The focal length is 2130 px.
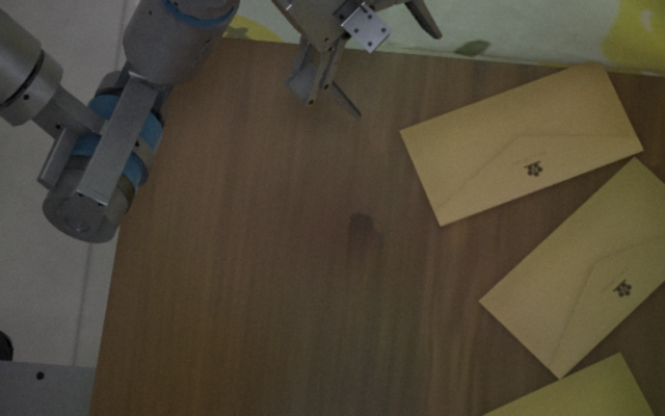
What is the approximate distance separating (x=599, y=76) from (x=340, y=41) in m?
0.39

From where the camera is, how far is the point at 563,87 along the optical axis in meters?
2.08

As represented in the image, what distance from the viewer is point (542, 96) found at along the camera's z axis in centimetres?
208.2

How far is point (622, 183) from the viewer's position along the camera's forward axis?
2.05 m

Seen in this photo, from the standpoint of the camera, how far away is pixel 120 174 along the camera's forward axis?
1755 millimetres

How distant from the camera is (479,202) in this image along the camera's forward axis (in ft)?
6.71

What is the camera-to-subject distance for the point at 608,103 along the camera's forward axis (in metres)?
2.08

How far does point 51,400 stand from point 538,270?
68.3cm

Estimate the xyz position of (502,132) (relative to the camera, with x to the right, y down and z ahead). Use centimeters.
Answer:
(16.5, -7.3, 207.1)

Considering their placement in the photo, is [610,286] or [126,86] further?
[610,286]

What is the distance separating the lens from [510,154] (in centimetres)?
205.9

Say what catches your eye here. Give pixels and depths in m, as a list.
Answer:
- tan envelope (589,291): 2.006 m

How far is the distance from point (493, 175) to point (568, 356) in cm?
19.4

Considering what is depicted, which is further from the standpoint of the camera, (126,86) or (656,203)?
(656,203)

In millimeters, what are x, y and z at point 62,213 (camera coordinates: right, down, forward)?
(-224, 5, 1772)

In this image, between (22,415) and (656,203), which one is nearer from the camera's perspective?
(656,203)

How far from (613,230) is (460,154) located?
16.4 centimetres

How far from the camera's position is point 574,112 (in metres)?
2.08
